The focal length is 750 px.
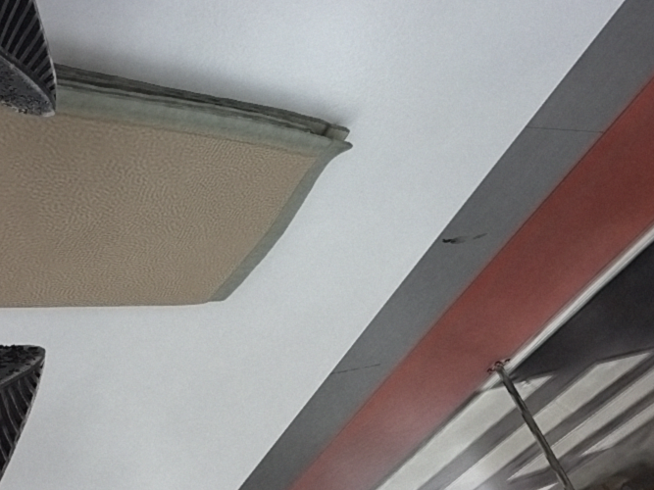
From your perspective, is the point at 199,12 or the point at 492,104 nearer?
the point at 199,12

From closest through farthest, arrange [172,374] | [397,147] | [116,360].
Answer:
[397,147], [116,360], [172,374]

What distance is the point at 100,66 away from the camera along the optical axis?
32.4 centimetres

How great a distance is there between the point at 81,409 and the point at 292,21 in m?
0.367

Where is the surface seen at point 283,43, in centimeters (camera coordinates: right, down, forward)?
(-2.1, -9.6, 35.5)

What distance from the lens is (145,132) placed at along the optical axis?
13.37 inches

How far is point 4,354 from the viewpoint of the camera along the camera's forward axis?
0.180 metres

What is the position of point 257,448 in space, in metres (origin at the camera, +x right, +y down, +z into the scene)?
(-0.075, 0.218, 0.799)

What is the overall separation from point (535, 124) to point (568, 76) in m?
0.168

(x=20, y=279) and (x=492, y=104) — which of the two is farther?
(x=492, y=104)

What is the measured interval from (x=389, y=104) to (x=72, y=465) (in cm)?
43.8

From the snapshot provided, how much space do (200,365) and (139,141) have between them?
287 millimetres

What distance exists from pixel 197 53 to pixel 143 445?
443 mm

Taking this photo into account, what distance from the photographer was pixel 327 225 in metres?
0.499

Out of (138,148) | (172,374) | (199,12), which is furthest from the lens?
(172,374)

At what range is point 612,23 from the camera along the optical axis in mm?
1811

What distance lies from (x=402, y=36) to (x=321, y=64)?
45 millimetres

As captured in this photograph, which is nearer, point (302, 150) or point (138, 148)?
point (138, 148)

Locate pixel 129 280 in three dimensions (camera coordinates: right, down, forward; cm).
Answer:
(-11.5, 2.1, 43.5)

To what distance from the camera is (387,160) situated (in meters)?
0.465

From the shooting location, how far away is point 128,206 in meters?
0.375

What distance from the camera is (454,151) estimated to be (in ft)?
1.595

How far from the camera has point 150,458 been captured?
27.78 inches
